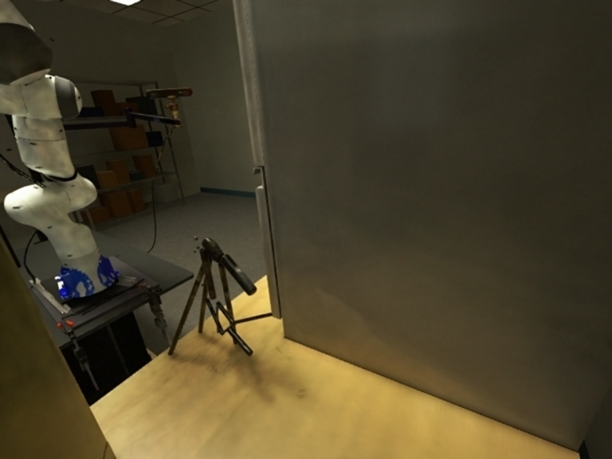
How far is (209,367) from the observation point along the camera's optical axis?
0.516m

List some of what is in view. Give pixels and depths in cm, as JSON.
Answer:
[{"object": "black tripod", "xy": [212, 252], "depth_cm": 44.7}]

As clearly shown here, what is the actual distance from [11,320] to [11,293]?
0.080 feet

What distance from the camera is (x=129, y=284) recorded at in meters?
1.072

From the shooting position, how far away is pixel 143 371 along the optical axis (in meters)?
0.516

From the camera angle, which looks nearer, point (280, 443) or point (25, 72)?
point (280, 443)

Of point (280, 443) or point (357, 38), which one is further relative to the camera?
point (280, 443)

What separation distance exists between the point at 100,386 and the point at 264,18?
1628mm

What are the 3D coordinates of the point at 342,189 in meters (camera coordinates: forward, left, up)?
(0.389, -0.050, 0.056)

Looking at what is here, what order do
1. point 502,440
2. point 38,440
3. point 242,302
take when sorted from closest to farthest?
point 38,440, point 502,440, point 242,302

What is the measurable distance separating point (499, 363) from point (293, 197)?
361 mm

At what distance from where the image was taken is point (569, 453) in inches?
14.15

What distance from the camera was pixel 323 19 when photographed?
0.322 metres

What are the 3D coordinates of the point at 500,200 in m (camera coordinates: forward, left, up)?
(0.302, -0.209, 0.031)

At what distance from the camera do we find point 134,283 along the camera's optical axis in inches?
42.45

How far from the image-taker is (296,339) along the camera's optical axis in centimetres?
55.8

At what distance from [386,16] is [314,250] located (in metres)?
0.311

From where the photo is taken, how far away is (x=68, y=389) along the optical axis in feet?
1.011
